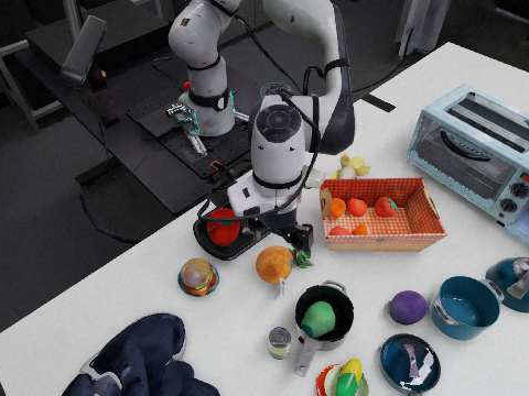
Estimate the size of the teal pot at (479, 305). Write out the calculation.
Real size: about 13.1 cm
Edges: (457, 339), (472, 278)
Size in pixels = sqrt((472 - 457)^2 + (339 - 278)^2) = 63 px
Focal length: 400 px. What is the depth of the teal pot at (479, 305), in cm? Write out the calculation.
Depth = focal length * real size / size in pixels = 400 * 13.1 / 63 = 83.2 cm
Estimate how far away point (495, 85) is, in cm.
141.8
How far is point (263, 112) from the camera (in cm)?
61.4
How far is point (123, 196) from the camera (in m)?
2.148
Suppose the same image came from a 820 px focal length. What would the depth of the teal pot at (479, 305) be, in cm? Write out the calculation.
Depth = focal length * real size / size in pixels = 820 * 13.1 / 63 = 170.5 cm
